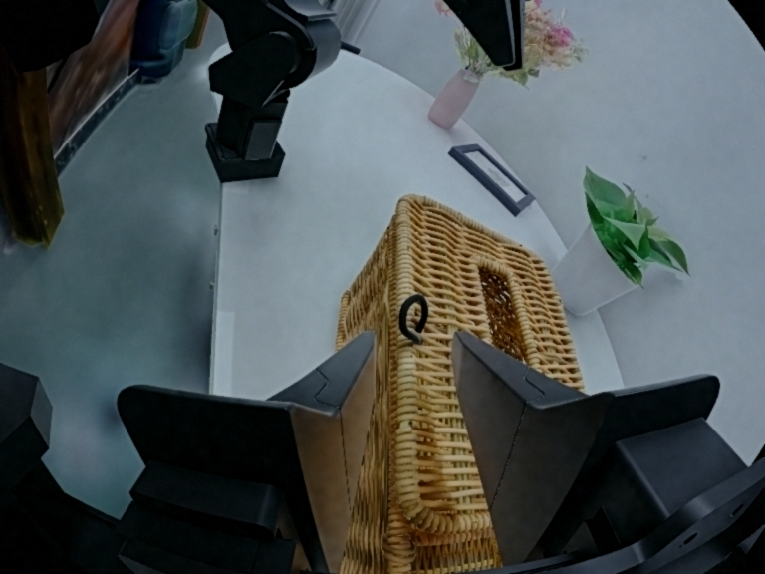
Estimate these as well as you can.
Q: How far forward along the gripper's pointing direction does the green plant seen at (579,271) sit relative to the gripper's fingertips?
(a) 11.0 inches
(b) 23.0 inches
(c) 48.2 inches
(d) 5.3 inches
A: a
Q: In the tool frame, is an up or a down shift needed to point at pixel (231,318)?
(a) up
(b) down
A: b
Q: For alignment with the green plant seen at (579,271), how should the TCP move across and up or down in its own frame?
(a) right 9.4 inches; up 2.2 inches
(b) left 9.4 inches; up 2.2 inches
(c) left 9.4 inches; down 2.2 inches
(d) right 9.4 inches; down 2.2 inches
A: d
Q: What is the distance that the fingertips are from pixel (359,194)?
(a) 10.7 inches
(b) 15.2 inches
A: a
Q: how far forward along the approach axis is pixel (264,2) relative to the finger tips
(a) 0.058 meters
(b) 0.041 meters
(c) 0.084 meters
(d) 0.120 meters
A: d
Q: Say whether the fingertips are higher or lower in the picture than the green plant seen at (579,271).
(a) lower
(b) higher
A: a
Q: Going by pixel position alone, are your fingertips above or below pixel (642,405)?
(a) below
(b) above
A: b
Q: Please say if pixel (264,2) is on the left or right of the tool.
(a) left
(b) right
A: a
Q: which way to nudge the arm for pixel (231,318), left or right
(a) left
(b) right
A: a
